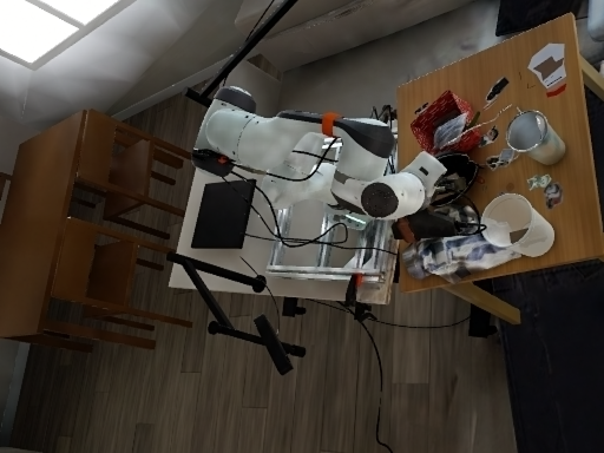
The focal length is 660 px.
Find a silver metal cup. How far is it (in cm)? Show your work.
Location: (542, 150)
Endpoints: (509, 123), (564, 148)
Size in pixels = sqrt((564 - 509)^2 + (148 - 123)^2) = 60 px
Actual size: about 13.8 cm
Distance from the camera = focal length * actual size / size in pixels = 660 * 13.8 / 60 = 151.8 cm
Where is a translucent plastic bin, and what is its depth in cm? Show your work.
Location: (540, 235)
Endpoints: (489, 203), (541, 254)
Size in pixels = sqrt((541 - 489)^2 + (254 - 203)^2) = 73 px
Actual size: about 16.0 cm
Distance from the camera = focal length * actual size / size in pixels = 660 * 16.0 / 73 = 144.7 cm
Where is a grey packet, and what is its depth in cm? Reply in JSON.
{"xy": [445, 137], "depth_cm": 159.8}
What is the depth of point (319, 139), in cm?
180.5
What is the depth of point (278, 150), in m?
1.385
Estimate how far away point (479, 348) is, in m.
2.499
